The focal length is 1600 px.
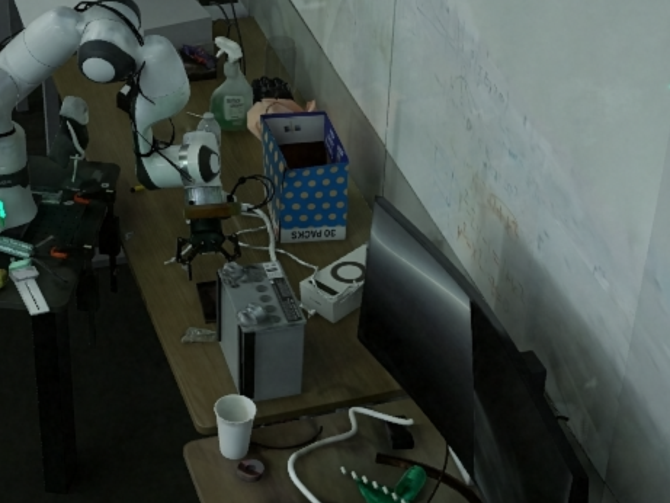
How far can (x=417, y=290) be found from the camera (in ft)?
10.193

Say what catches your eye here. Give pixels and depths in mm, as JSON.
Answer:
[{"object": "white paper cup", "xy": [236, 415], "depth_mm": 3361}, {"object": "grey box", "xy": [273, 353], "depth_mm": 3427}, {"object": "white product box", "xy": [340, 276], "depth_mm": 3777}, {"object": "blue snack box", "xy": [297, 210], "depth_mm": 3930}, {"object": "monitor", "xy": [457, 358], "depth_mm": 3019}, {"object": "spray bottle", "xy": [234, 95], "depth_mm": 4335}]

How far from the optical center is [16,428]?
4461 millimetres

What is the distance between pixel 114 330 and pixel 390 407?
1545 mm

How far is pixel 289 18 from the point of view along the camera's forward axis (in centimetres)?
457.7

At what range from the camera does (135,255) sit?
3917 millimetres

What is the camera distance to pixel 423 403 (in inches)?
125.19

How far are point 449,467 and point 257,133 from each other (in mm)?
1312

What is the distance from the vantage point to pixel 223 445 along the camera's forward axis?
3.332m

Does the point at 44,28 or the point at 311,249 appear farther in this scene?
the point at 311,249

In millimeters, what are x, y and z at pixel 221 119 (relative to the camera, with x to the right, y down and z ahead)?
(-309, -359, 4383)

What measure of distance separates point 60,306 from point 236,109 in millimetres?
978

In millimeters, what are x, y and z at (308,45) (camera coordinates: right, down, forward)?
(-73, -571, 4438)

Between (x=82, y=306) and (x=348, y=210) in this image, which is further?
(x=348, y=210)

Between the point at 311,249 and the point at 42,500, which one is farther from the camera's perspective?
the point at 42,500

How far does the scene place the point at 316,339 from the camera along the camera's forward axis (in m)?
3.678

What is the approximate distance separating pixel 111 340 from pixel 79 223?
1005mm

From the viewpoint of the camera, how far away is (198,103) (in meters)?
4.516
